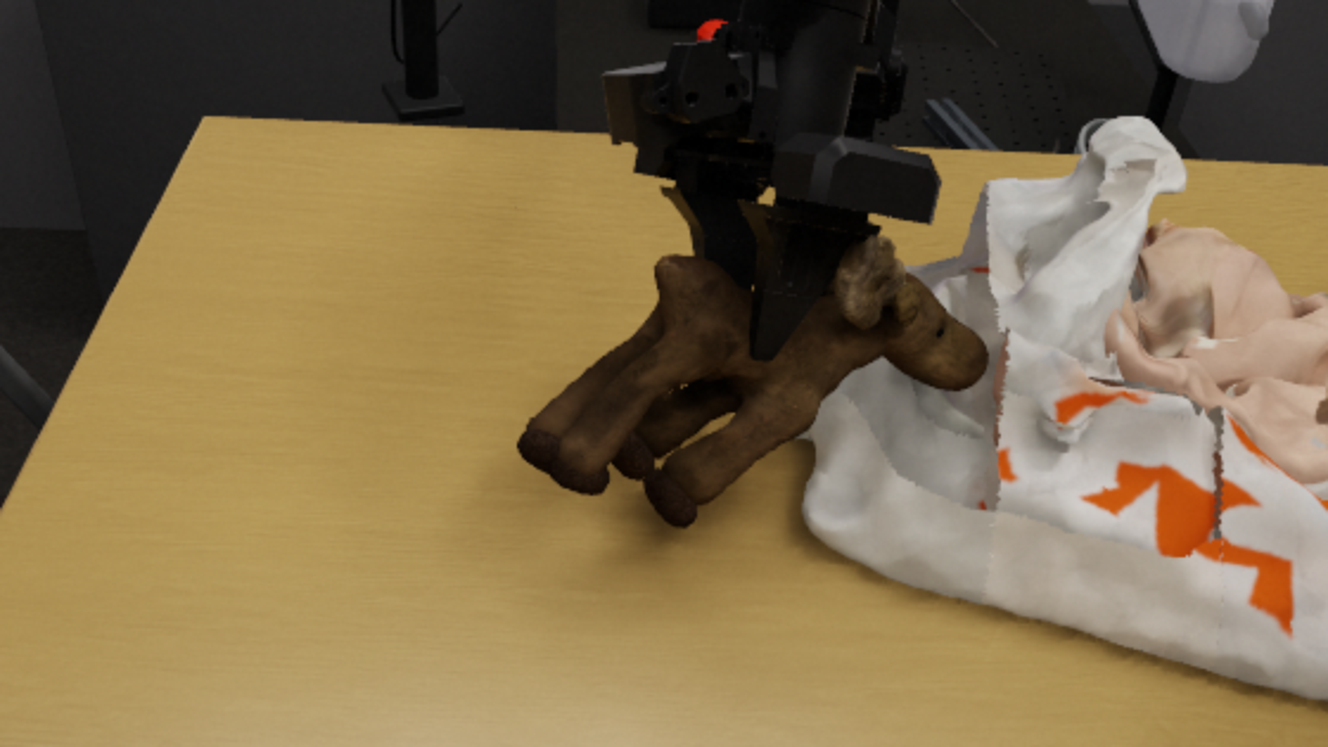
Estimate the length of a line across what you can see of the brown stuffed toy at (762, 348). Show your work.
True span ≈ 19.8 cm
Edges: (529, 464), (910, 275)
Span in the image = √((910 - 529)² + (464 - 275)²) = 425 px
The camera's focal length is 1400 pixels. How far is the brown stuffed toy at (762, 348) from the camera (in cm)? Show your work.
Depth = focal length × true span / span in the image = 1400 × 19.8 / 425 = 65.2 cm
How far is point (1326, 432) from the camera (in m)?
0.690
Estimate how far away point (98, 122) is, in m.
2.226
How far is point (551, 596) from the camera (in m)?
0.641
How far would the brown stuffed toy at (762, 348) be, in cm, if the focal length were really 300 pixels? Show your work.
Depth = focal length × true span / span in the image = 300 × 19.8 / 425 = 14.0 cm
